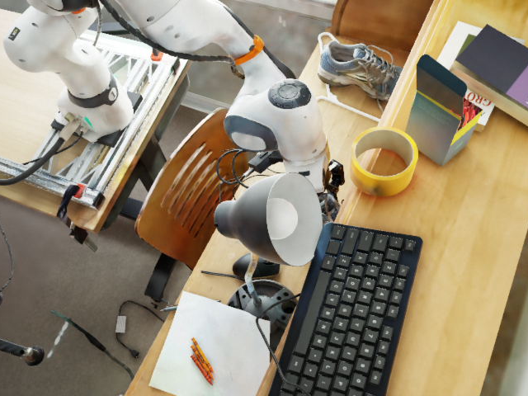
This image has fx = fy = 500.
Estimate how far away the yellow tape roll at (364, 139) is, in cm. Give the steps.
True span ≈ 10.1 cm
Edges: (370, 194), (392, 128)
Apparent span = √((392 - 370)² + (194 - 128)²) = 70 px
Depth = focal length · true span / apparent span = 500 · 10.1 / 70 = 72.1 cm
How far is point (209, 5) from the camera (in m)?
0.805
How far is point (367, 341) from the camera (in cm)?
62.4
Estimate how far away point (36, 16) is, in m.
1.025
